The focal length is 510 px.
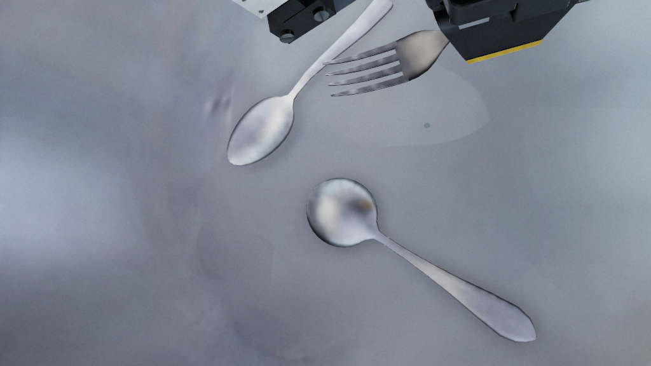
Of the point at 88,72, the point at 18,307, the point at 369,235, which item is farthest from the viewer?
the point at 88,72

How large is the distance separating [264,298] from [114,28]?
0.714ft

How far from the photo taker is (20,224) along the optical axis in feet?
0.977

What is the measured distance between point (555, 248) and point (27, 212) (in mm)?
313

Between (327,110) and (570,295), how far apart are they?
0.197 meters

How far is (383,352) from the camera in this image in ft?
1.013

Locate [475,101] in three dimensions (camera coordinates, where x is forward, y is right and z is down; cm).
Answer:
(33.2, 9.9, -5.4)

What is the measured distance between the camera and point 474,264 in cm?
30.7

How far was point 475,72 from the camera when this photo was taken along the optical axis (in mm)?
338

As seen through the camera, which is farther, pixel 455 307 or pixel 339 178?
pixel 339 178

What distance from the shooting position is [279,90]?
1.256ft

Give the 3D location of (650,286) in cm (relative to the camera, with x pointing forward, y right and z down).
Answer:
(27.2, 17.5, 5.6)

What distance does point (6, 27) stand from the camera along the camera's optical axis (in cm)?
31.5

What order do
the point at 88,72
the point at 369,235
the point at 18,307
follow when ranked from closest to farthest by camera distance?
the point at 18,307 → the point at 369,235 → the point at 88,72

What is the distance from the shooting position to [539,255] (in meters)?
0.297

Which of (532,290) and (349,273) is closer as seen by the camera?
(532,290)

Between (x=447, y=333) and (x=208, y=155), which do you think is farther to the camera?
(x=208, y=155)

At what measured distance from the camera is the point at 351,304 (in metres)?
0.324

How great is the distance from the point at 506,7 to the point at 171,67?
0.923 feet

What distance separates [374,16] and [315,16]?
0.621 ft

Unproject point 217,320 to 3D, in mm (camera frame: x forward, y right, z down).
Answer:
(331, -70, 90)

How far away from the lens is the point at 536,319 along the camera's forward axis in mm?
288

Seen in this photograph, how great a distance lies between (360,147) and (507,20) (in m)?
0.155
